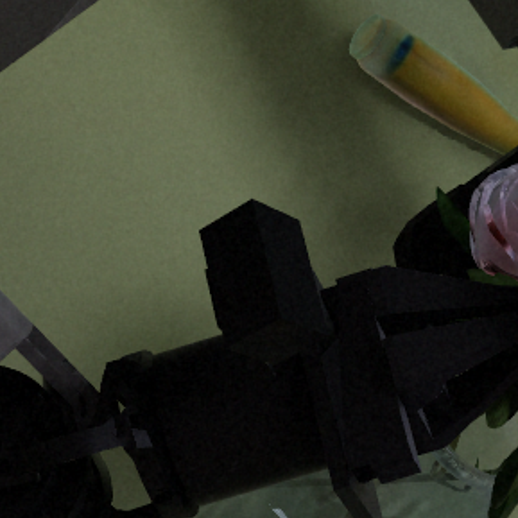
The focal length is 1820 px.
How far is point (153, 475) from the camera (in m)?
0.623
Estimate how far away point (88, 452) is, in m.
0.608
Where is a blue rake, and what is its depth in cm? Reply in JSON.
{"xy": [405, 76], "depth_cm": 104.2}
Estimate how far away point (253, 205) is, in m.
0.558
